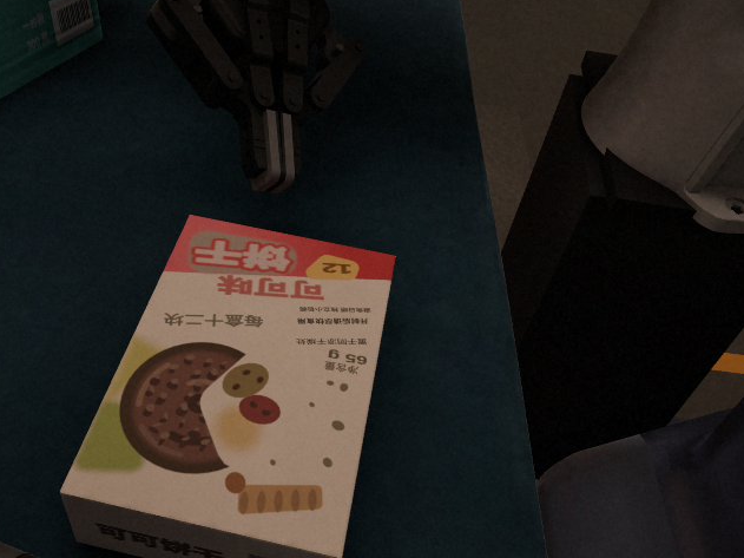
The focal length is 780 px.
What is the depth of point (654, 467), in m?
0.531
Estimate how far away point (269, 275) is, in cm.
34.7
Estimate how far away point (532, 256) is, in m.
0.596
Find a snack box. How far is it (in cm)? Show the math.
Position in the image: (211, 407)
Opposite edges: (114, 375), (365, 425)
Size in pixels = sqrt((365 - 114)**2 + (425 - 375)**2) = 256 px
Actual size ~ 9.9 cm
Distance = focal length * actual size / size in pixels = 780 * 9.9 / 256 = 30.2 cm
